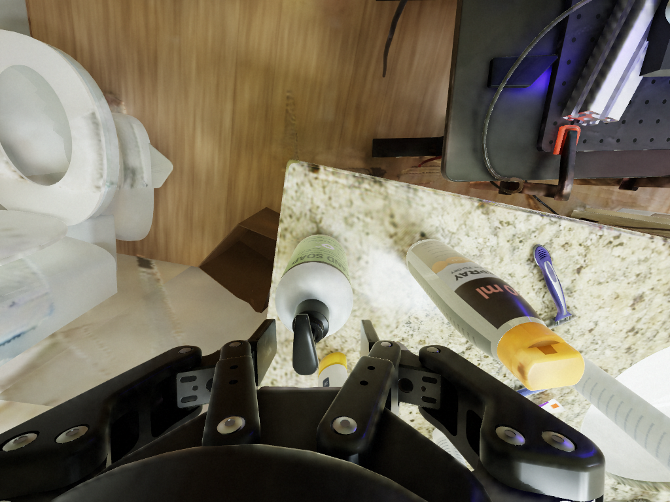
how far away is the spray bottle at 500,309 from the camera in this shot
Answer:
16.0 cm
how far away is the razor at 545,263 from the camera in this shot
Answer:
30.7 cm
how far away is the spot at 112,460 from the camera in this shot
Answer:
7.4 cm
